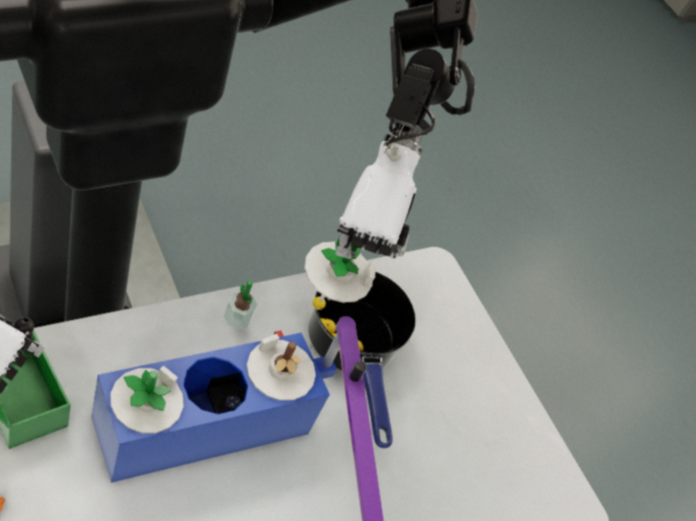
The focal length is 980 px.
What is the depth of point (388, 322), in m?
1.725
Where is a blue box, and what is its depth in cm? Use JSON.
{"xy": [202, 425], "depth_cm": 140.4}
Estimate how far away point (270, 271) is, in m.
2.707
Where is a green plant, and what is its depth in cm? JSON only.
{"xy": [156, 409], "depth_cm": 139.7}
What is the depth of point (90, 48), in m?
1.364
